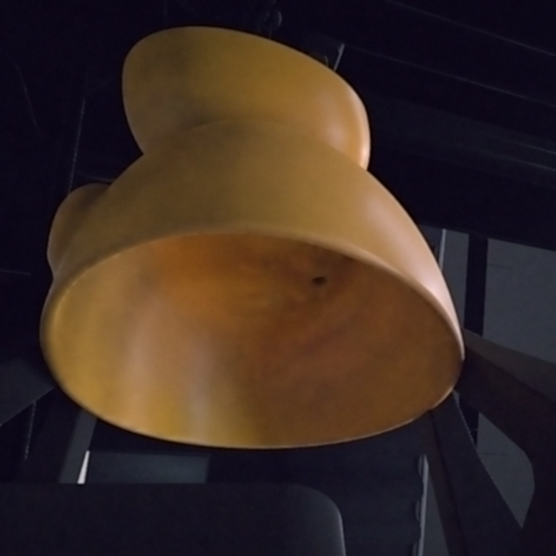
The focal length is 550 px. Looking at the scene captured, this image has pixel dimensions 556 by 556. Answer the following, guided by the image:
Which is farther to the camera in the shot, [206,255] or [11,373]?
[206,255]

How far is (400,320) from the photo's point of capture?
12.5cm

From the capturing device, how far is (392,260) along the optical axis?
0.064m

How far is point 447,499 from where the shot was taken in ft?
0.353

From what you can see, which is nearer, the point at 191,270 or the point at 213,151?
the point at 213,151

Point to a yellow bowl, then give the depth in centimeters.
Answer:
[207,281], 13.6 centimeters

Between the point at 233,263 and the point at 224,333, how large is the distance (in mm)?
39

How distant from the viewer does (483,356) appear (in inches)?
3.55

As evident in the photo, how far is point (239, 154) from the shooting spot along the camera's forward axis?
0.063 m

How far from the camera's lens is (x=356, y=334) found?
0.146 m

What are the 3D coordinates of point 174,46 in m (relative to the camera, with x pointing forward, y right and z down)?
(0.096, -0.018, -0.040)

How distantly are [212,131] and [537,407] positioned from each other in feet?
0.183

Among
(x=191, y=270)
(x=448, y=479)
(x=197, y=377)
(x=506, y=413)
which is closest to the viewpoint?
(x=506, y=413)

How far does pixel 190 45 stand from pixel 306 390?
0.105m

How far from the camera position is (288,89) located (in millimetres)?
98

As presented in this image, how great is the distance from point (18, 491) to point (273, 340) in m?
0.115

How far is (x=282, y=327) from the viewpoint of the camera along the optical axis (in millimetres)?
160

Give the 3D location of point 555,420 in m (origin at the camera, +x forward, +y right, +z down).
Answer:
(0.069, 0.035, 0.018)
